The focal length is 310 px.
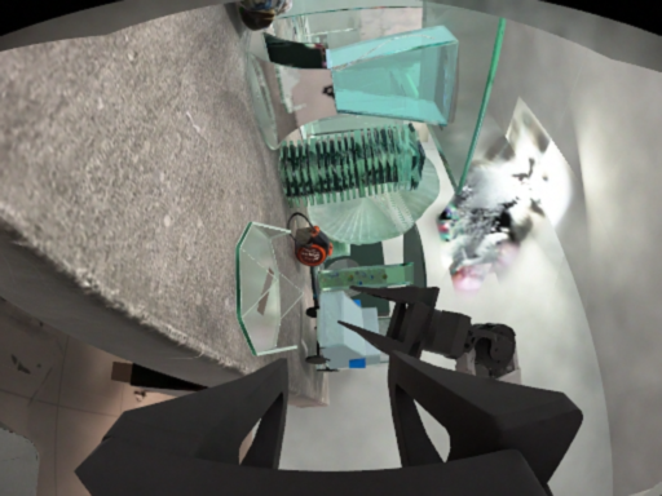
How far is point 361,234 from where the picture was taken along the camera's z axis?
0.692 metres

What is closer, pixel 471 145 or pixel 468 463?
pixel 468 463

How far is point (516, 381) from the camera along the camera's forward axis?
1.195 feet

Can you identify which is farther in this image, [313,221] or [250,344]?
[313,221]

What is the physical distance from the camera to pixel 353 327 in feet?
1.166

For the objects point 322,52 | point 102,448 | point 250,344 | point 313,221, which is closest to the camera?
point 102,448

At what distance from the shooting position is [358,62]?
0.363m

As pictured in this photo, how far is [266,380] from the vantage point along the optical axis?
79mm

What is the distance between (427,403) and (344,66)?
0.411 metres

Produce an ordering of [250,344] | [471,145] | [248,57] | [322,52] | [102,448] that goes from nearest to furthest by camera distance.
1. [102,448]
2. [250,344]
3. [248,57]
4. [471,145]
5. [322,52]

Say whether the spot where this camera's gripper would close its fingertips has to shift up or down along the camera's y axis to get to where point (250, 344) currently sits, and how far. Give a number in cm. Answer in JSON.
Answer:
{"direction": "down", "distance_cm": 4.6}

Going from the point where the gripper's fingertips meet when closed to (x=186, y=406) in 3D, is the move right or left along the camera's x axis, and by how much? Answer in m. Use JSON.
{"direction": "left", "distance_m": 0.031}

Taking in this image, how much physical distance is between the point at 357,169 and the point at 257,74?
0.722 ft

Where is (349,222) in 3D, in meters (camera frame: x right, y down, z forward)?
(0.043, -0.058, 0.718)

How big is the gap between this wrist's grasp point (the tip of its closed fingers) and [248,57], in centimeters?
38.1

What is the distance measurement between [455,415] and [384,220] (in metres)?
0.651

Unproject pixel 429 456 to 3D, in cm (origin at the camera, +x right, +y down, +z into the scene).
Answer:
(3.1, 6.5, 7.8)

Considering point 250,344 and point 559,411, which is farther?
point 250,344

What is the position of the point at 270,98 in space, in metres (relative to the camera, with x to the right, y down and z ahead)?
(-0.085, -0.212, 0.401)

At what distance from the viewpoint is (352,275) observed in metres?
0.778

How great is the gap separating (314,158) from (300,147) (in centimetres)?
3.0

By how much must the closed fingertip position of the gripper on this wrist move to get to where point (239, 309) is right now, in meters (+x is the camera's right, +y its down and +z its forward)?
(-0.084, 0.008, 0.152)

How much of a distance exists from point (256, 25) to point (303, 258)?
394 millimetres

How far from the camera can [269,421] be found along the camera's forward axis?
93 mm

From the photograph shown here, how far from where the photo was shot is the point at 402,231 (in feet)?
2.186

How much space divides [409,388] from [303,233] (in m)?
0.474

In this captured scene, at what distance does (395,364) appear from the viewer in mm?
102
